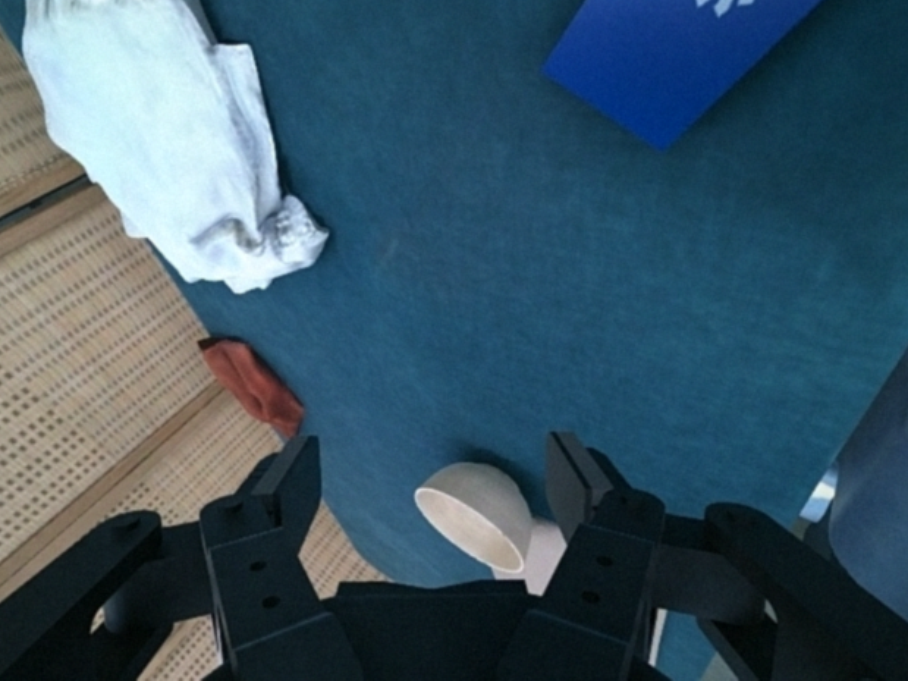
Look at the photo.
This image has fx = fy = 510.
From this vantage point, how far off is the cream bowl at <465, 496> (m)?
0.430 m

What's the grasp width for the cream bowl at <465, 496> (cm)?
10.4 cm

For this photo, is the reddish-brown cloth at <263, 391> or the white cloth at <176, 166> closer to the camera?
the white cloth

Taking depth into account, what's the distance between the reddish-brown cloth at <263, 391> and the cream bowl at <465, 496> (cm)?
34.9 cm

